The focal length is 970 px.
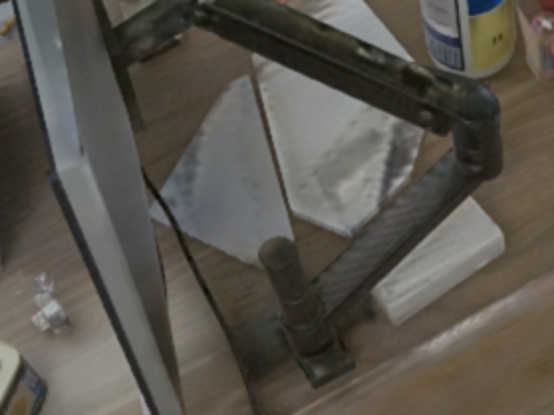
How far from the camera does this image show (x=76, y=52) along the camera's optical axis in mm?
722

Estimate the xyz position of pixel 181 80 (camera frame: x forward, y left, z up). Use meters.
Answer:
(1.272, 0.125, 0.167)

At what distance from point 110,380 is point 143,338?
31.8cm

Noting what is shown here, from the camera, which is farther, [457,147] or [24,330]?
[24,330]

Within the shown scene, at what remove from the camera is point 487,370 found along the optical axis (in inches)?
36.56

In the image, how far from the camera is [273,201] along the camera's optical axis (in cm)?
113.0

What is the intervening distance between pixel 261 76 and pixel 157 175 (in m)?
0.183

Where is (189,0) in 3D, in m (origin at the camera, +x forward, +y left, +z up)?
(0.916, 0.083, 0.196)

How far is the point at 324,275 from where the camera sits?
96.1 cm

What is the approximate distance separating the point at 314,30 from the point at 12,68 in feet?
1.976

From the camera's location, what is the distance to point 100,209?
0.630 meters

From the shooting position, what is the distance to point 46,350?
42.92 inches

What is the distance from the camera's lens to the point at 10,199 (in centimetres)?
122.2

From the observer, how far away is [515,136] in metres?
1.114

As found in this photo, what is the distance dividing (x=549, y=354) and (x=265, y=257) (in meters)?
0.294

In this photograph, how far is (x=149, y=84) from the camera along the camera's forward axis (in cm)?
128.0

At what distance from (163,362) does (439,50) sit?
55.2 centimetres

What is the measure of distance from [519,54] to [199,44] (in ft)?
1.379

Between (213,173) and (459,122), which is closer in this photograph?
(459,122)

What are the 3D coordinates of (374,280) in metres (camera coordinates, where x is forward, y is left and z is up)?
(0.956, -0.096, -0.072)

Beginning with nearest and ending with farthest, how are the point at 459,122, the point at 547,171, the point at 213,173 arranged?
the point at 459,122
the point at 547,171
the point at 213,173

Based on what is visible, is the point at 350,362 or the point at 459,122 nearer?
the point at 459,122

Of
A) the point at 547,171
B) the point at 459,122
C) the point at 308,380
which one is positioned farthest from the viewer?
the point at 547,171
